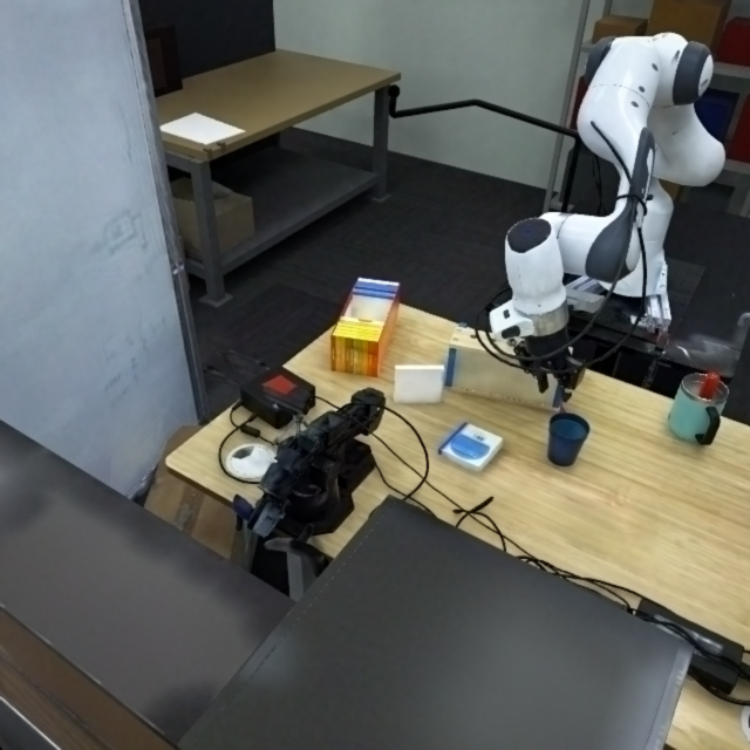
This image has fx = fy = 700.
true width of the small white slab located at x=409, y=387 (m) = 0.10
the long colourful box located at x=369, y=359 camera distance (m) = 1.52
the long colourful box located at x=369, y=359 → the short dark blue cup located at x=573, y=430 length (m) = 0.45
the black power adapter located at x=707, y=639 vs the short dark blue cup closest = black power adapter
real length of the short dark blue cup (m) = 0.10
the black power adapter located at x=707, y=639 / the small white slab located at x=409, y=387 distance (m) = 0.70
